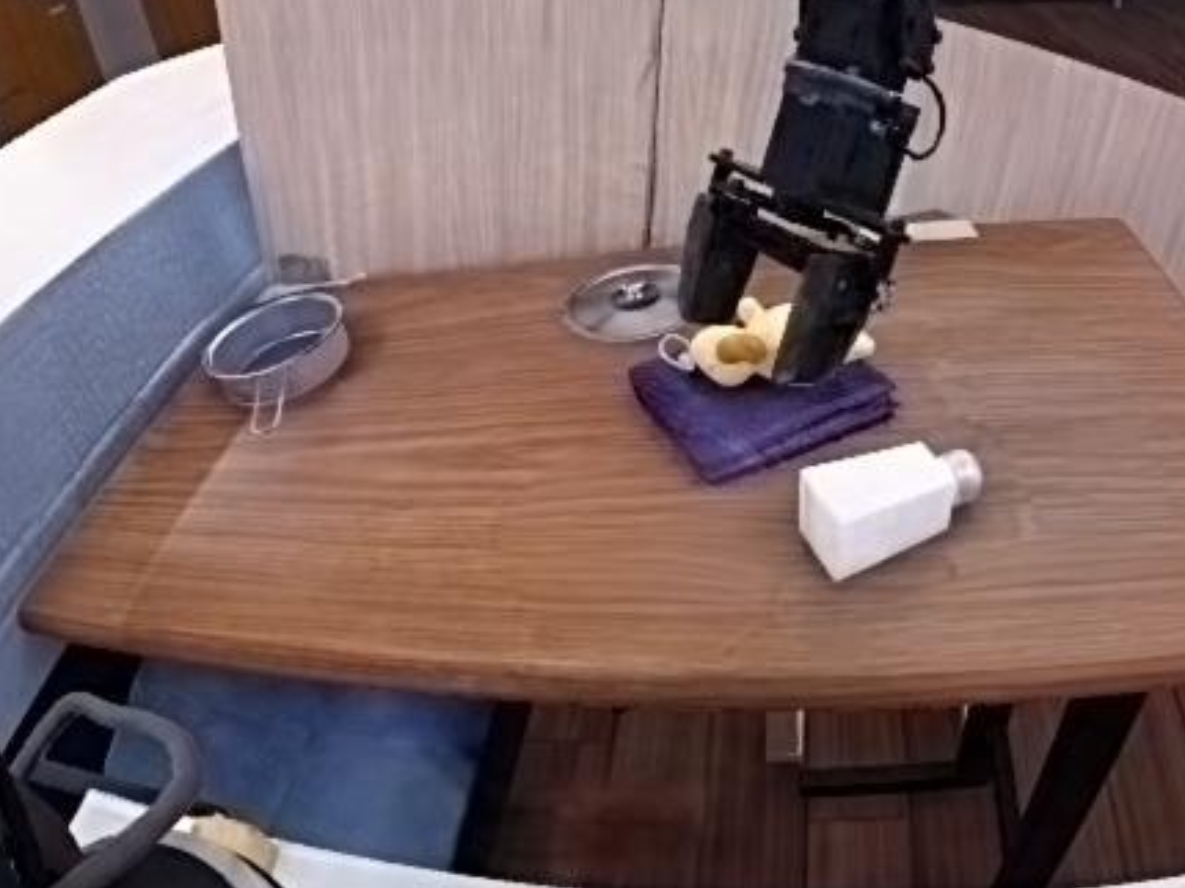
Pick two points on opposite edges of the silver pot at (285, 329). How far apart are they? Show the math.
Physical size ≈ 9.4 cm
Edges: (226, 394), (344, 303)
Size in the image = sqrt((344 - 226)^2 + (394 - 303)^2) = 149 px
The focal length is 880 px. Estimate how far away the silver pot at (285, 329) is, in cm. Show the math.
Distance = focal length * physical size / size in the image = 880 * 9.4 / 149 = 55.5 cm
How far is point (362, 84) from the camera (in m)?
0.56
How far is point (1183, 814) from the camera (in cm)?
75.4
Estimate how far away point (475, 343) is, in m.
0.53
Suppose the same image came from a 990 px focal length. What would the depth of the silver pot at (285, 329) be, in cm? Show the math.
Distance = focal length * physical size / size in the image = 990 * 9.4 / 149 = 62.5 cm
